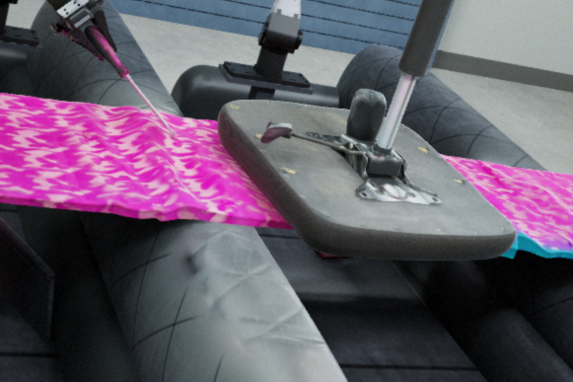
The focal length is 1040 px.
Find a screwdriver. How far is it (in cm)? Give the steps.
Pixel: (107, 51)
Opposite edges: (87, 26), (166, 128)
Span in pixels = sqrt((166 - 87)^2 + (128 - 26)^2) = 129 px
True span: about 22.7 cm
Distance from the camera = focal length * true span / span in pixels = 1040 * 22.7 / 129 = 183.0 cm
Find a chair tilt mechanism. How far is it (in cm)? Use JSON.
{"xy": [365, 122], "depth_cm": 188.9}
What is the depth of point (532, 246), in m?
1.96
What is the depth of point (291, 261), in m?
2.47
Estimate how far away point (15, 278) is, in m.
1.92
